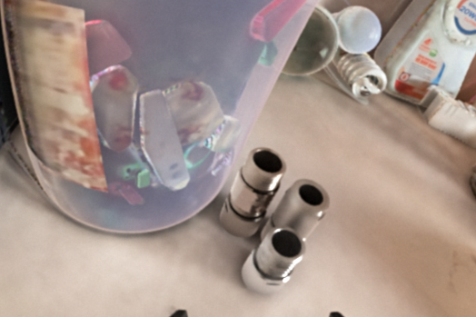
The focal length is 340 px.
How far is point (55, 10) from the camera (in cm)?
8.0
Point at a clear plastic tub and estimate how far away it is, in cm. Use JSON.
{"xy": [185, 1], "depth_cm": 8.6}
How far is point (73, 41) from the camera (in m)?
0.09
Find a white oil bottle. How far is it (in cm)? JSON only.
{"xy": [439, 34], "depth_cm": 36.5}
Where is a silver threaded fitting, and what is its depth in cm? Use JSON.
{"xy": [263, 184], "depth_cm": 18.0}
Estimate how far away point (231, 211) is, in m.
0.20
